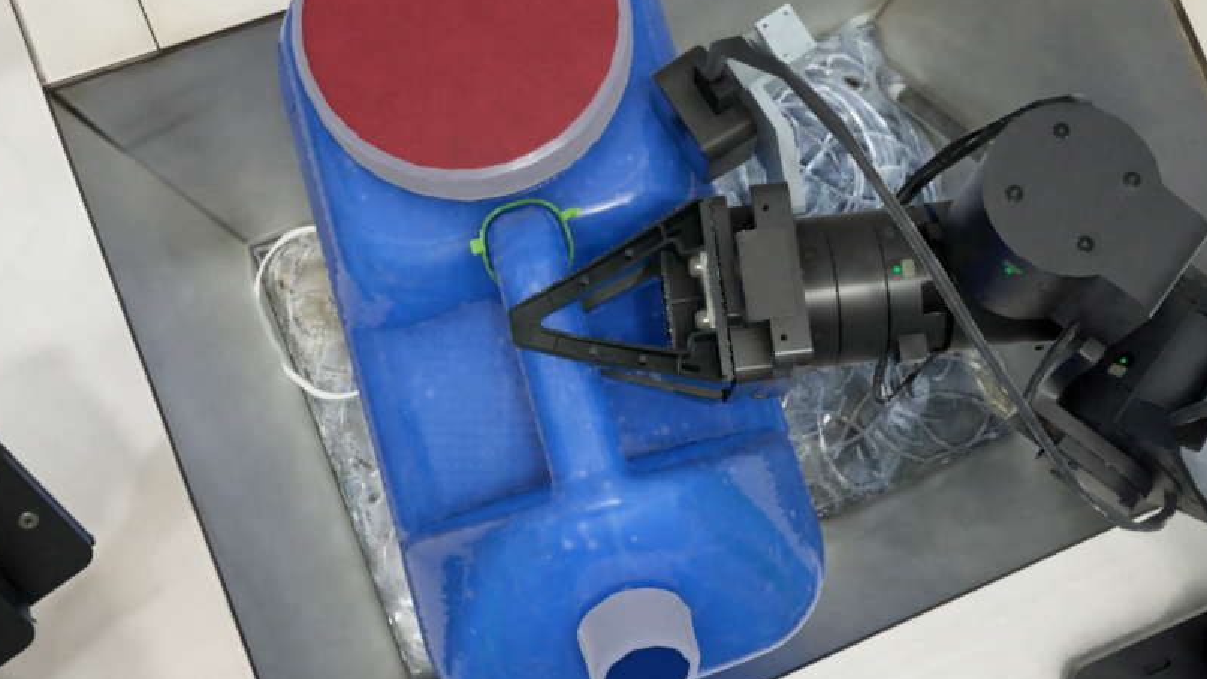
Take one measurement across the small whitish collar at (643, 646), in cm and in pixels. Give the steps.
Real size ~ 4.1 cm
Edge pixels: (586, 665), (693, 631)
Apparent size = sqrt((693 - 586)**2 + (665 - 631)**2) = 112 px
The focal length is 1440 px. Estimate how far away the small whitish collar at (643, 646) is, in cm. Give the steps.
Distance from the camera = focal length * real size / apparent size = 1440 * 4.1 / 112 = 52.7 cm
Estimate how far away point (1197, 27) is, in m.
0.81
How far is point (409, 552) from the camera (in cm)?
57.6
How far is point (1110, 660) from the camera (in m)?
0.73
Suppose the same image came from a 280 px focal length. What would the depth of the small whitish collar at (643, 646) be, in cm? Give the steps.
Distance from the camera = focal length * real size / apparent size = 280 * 4.1 / 112 = 10.2 cm
